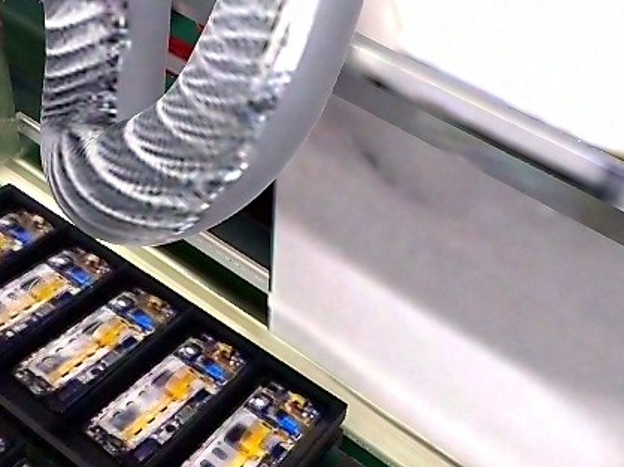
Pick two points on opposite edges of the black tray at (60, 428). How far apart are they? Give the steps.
True size ≈ 19.9 cm
Edges: (32, 429), (154, 277)
Size in the image = √((154 - 32)² + (429 - 277)²) = 195 px
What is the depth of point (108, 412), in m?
0.718
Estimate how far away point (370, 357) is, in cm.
75.5
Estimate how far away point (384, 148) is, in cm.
58.3
